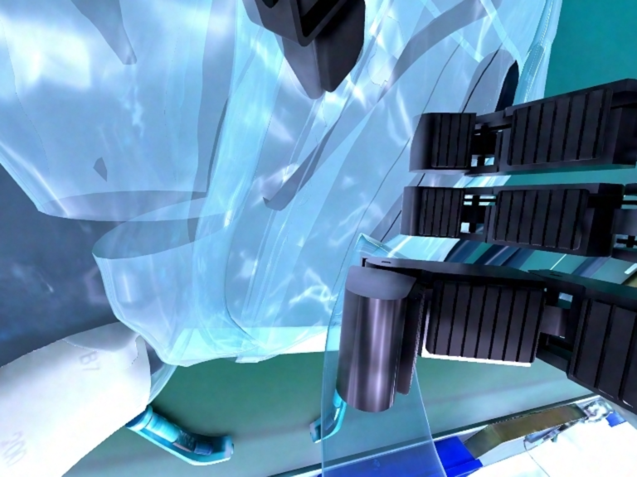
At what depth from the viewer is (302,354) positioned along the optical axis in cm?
26.3

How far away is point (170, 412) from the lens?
25.9cm

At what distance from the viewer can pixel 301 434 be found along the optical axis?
393mm

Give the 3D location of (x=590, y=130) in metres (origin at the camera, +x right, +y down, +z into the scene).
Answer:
(0.086, -0.034, 0.079)

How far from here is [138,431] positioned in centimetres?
22.5

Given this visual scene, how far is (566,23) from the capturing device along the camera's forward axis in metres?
0.134

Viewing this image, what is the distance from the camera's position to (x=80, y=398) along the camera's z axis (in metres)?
0.082

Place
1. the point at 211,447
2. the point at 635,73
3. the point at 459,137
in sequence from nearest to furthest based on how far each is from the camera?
1. the point at 459,137
2. the point at 635,73
3. the point at 211,447

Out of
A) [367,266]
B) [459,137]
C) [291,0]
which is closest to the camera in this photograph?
[291,0]

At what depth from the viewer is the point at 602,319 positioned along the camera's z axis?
58mm

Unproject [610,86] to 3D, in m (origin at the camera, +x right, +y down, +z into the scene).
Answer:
(0.089, -0.047, 0.077)

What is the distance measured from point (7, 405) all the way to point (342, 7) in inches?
5.45

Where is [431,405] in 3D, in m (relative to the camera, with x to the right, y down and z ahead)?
(0.223, 0.329, 0.494)

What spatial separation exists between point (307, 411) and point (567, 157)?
0.392 m

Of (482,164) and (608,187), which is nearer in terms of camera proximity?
(608,187)

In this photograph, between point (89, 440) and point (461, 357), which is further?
point (89, 440)

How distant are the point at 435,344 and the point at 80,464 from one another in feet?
1.347

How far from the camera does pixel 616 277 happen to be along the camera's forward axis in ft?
1.160

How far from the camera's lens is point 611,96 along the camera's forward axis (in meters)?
0.076

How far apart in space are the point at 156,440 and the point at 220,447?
0.099 m

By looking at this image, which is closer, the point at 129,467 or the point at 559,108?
the point at 559,108

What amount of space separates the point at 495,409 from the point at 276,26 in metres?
0.937

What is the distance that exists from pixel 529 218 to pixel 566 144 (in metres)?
0.026
